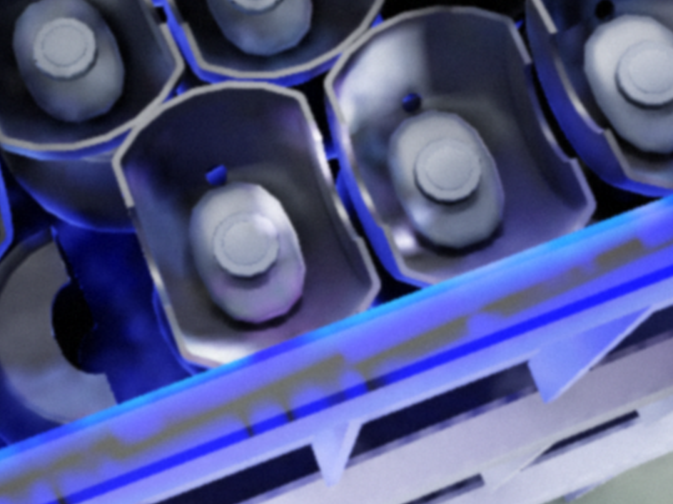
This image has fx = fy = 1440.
[request] Using depth, how far is the point at [20, 199] from the black loudspeaker half shell located at [301, 261]? Measure in m. Return JSON.
[reply] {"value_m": 0.135}
[request] How far does the camera sit from the point at [109, 119]? Measure in m. Return JSON.
[reply] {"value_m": 0.444}
[request] Estimate the camera's range to the point at [672, 67]. Measure in m. Return JSON.
[reply] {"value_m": 0.421}
[request] Give me the range from the camera to the black loudspeaker half shell located at [301, 261]. Measure in m. Return JSON.
[reply] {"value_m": 0.428}
